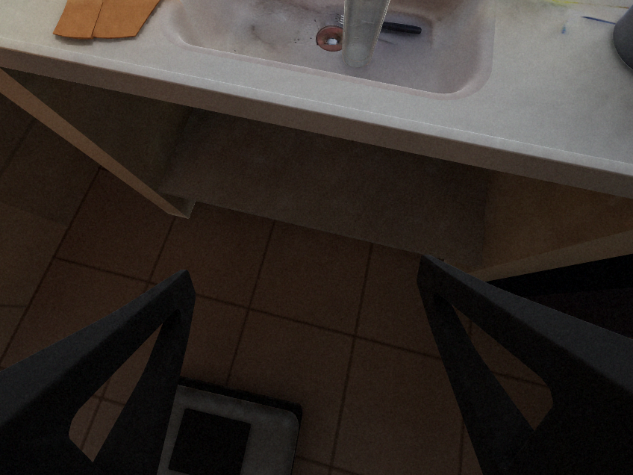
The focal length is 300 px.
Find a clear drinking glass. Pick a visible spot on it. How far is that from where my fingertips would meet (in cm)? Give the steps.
Where the fingertips would meet: pixel (305, 275), depth ~ 11.8 cm
Clear drinking glass: pixel (369, 5), depth ~ 40.6 cm
Ahead = object depth - fingertip depth = 40.6 - 11.8 = 28.8 cm
Right of the fingertips ~ 8.5 cm
Down from the fingertips ~ -31.3 cm
Distance = sqrt(ahead**2 + right**2 + down**2) = sqrt(28.8**2 + 8.5**2 + (-31.3)**2) = 43.4 cm
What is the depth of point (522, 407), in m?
1.037
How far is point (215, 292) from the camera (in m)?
1.164
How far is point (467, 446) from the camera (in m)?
1.002
